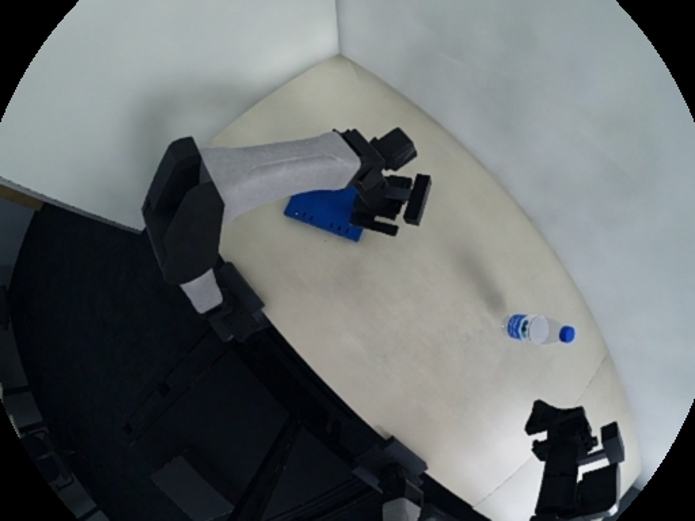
Q1. If I drew a straight line from pixel (397, 383) to pixel (269, 312), how long would it be (centimetres)?
A1. roughly 34.5 centimeters

Q2. If I drew a straight line from the water bottle at pixel (519, 327) to pixel (414, 352), how long would it be (centimetres)?
A2. roughly 25.0 centimeters

Q3. If I drew a straight line from pixel (147, 395) to pixel (212, 463), how long would it be (centimetres)?
A3. roughly 29.4 centimeters

Q4. If I drew a straight line from pixel (288, 286) to pixel (173, 494), how long would it be (centimetres)?
A4. roughly 83.9 centimeters

Q5. Compute the depth of the water bottle at pixel (519, 327) in camera coordinates. Use centimetres.
A5. The water bottle at pixel (519, 327) sits about 47.1 centimeters away.

Q6. How far is pixel (414, 352) from where the picture was taken (centimetres)?
A6. Depth: 56.0 centimeters.

Q7. What's the z-distance of pixel (212, 463) from the camera (centimetres)?
A7. That's 53.2 centimeters.

Q8. How far is pixel (269, 312) from where the picture was taken (centimetres)?
A8. Estimated at 58.2 centimeters.

